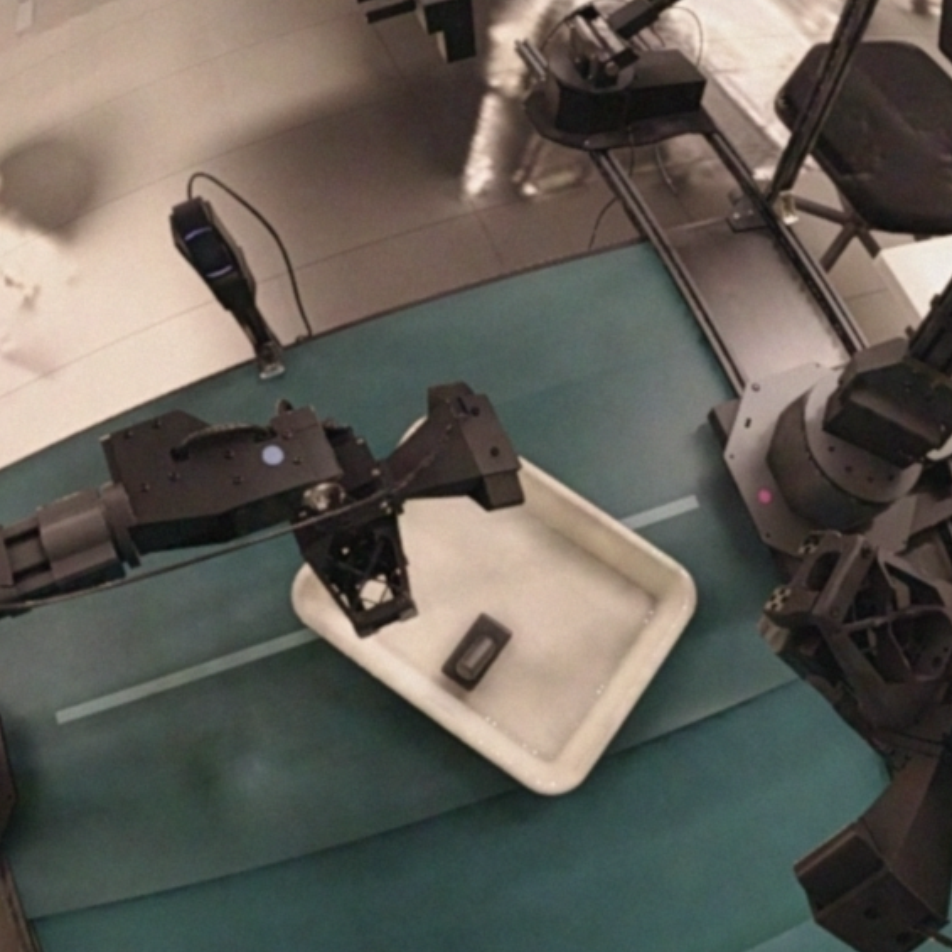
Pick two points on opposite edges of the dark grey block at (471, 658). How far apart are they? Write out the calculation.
True span: about 6.3 cm
Edge pixels: (455, 682), (498, 621)
Apparent span = sqrt((498 - 455)^2 + (682 - 621)^2) = 75 px
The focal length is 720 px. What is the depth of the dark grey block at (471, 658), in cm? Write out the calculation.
Distance from the camera = focal length * true span / apparent span = 720 * 6.3 / 75 = 60.5 cm
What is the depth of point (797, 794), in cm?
57.6
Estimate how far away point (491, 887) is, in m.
0.58
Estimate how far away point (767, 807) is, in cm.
57.6
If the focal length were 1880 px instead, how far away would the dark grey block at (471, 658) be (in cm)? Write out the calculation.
Distance from the camera = focal length * true span / apparent span = 1880 * 6.3 / 75 = 157.9 cm
